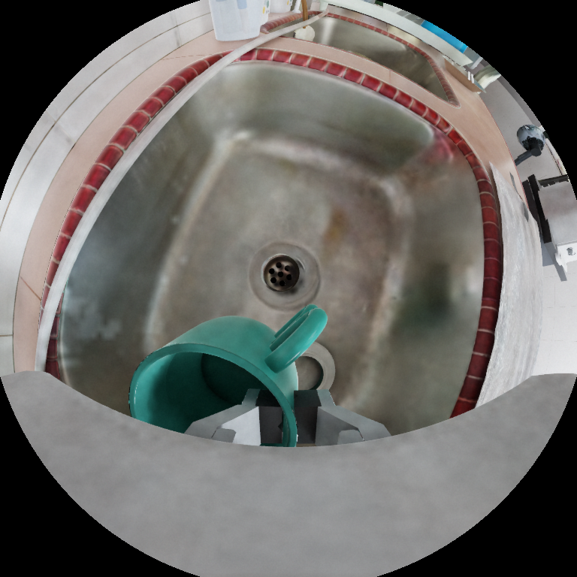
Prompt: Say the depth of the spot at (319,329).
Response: 3 inches.

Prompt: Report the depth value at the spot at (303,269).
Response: 11 inches.

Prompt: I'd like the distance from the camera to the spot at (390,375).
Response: 8 inches.

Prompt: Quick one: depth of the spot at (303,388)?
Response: 10 inches.

